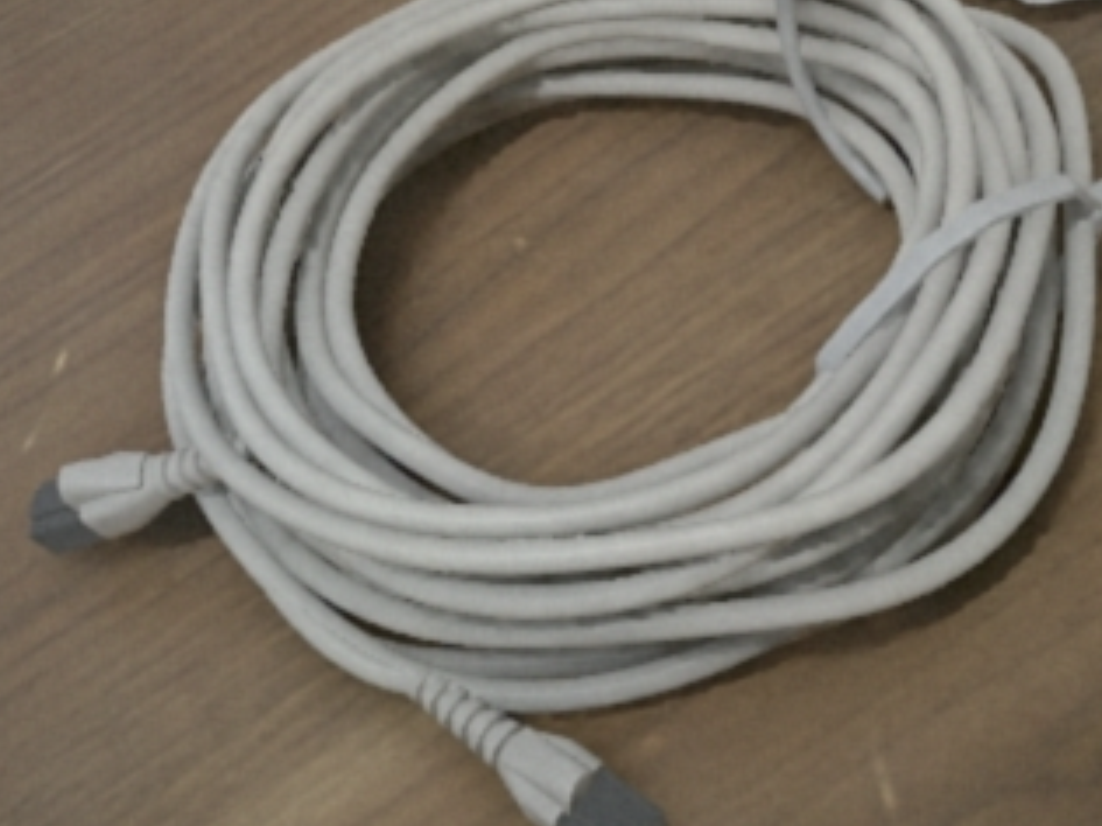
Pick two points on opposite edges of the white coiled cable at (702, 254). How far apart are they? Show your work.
True size ≈ 16.4 cm
Opposite edges: (291, 626), (976, 7)
Size in the image = √((976 − 291)² + (626 − 7)²) = 923 px
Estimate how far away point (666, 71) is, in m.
0.401
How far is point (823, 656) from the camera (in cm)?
32.0
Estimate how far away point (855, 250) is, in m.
0.373
